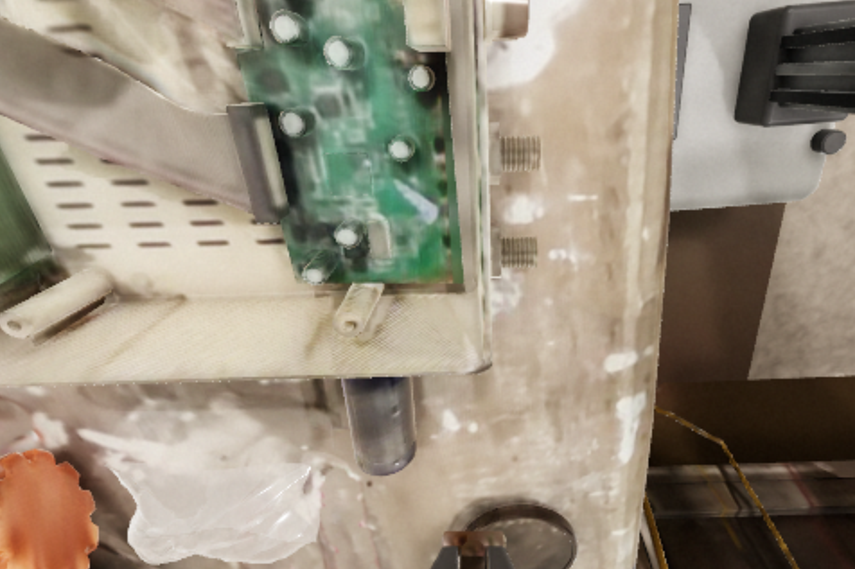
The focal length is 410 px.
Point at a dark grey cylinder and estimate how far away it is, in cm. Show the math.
Pixel: (379, 406)
Endpoints: (350, 427), (414, 422)
Apparent size = sqrt((414 - 350)^2 + (427 - 422)^2) = 64 px
True size: about 2.1 cm
Distance = focal length * true size / apparent size = 410 * 2.1 / 64 = 13.5 cm
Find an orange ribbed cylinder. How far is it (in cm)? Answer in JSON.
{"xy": [8, 514], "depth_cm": 13.3}
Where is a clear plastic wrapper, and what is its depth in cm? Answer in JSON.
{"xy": [275, 503], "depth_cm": 16.4}
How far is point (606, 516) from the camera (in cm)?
19.0
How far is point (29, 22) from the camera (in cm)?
10.3
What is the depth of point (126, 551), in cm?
19.6
